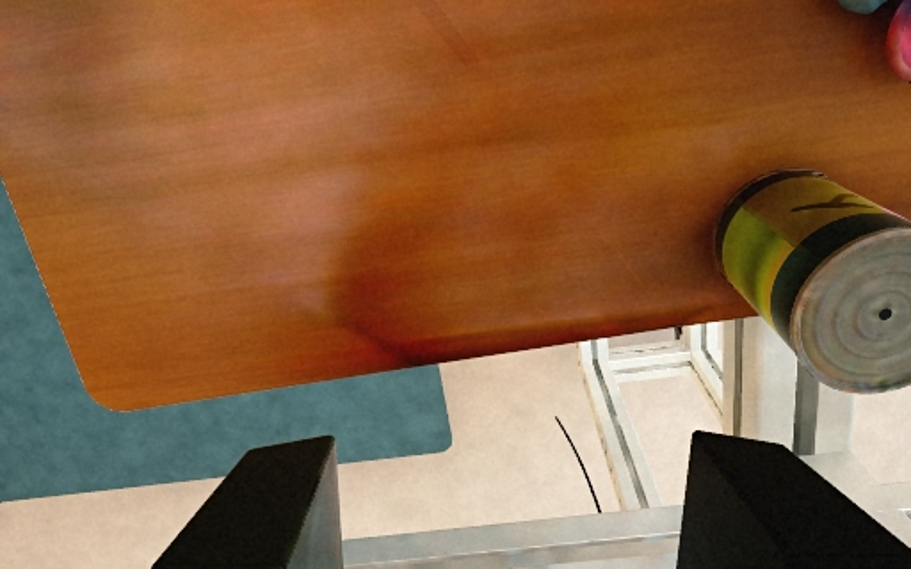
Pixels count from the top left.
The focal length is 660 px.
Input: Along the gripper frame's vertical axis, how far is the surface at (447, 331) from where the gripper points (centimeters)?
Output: down 2.1 cm
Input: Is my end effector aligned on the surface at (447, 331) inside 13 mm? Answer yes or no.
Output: no
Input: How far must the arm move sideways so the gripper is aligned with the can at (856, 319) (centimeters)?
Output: right 8.6 cm
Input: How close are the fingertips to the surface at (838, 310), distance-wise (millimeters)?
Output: 104 mm
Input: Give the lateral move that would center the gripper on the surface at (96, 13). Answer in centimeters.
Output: left 10.9 cm
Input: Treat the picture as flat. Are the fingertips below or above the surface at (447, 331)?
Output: below
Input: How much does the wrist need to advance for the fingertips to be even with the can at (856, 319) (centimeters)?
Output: 6.4 cm
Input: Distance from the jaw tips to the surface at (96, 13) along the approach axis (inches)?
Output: 4.6 in
